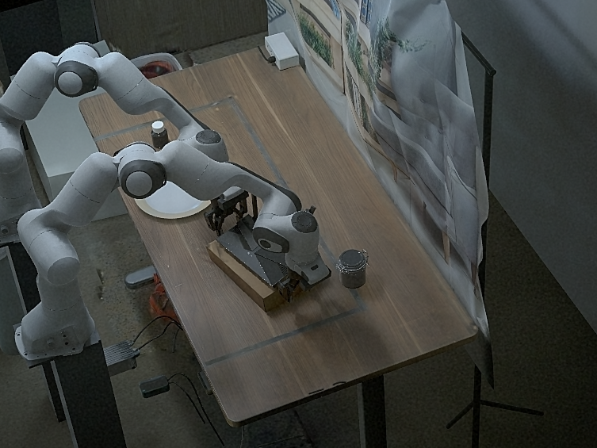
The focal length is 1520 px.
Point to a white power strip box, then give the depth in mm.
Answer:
[273,46], 5082 mm

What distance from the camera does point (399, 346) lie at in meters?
4.17

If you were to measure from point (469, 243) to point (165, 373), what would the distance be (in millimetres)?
1606

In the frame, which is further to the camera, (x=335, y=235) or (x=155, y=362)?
(x=155, y=362)

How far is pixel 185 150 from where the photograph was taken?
3.96 metres

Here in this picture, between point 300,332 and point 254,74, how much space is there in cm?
116.5

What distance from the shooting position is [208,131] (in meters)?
4.31

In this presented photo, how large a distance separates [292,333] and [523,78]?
1.49m

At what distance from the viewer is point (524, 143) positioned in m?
5.37

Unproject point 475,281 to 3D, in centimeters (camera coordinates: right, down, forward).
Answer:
(47.9, 15.7, 412.3)

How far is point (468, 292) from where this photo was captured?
13.809 ft

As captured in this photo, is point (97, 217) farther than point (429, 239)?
Yes

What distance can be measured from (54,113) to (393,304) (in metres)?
2.15

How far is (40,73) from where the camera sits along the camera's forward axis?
166.86 inches

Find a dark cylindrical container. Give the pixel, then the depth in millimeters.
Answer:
[351, 270], 4275 millimeters

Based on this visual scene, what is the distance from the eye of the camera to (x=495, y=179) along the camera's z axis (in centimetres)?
576.0

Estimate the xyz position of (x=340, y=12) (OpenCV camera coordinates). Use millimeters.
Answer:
(126, -635, 4567)

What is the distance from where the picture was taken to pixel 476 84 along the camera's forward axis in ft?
18.48

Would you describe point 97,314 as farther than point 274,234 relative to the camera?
Yes
